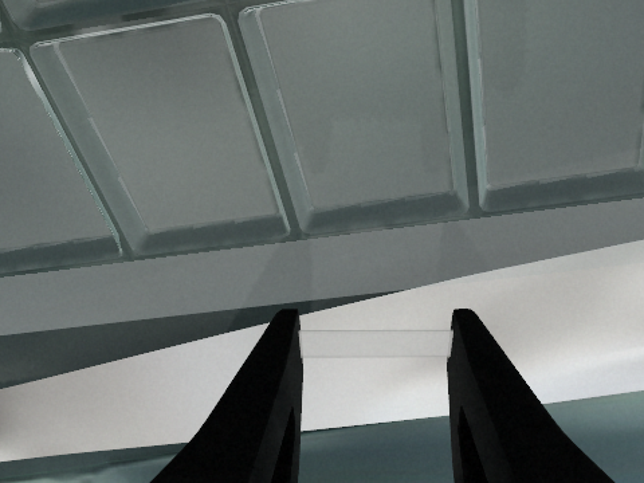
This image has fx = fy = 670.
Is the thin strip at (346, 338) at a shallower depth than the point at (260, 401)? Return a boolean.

False

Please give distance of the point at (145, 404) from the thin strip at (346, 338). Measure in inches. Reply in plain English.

Looks like 2.6 in.

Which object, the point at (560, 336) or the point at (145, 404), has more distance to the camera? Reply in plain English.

The point at (145, 404) is further away.

